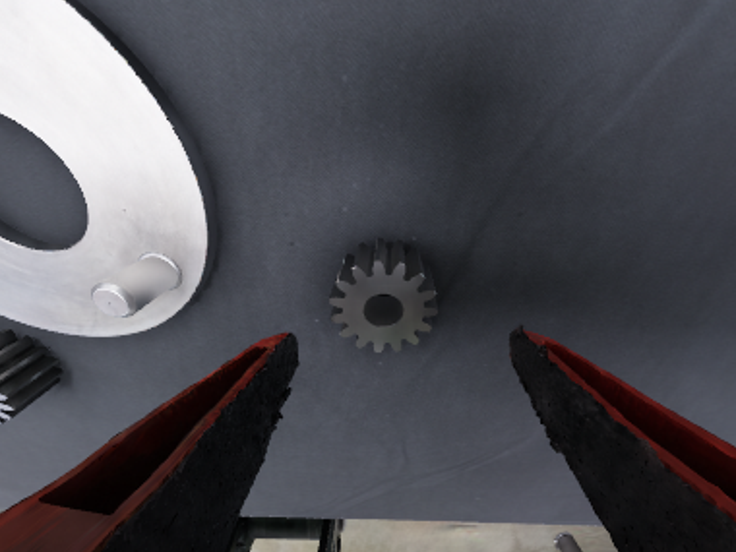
**Question:** Does the end effector have to travel left to line up with the silver carrier at column 8, row 62? (Y/N)
**Answer:** Y

**Question:** am i left of the spot at pixel column 163, row 314
(Y/N)
**Answer:** N

**Question:** is the spot at pixel column 336, row 312 left of the jaws
(Y/N)
**Answer:** Y

**Question:** What's the depth to the metal gear at column 411, row 314? I need it in metres. Round it.
**Answer:** 0.12 m

**Question:** Along the approach axis, how far is the silver carrier at column 8, row 62 ahead of the jaws? I need it in metres. Round it.
**Answer:** 0.03 m

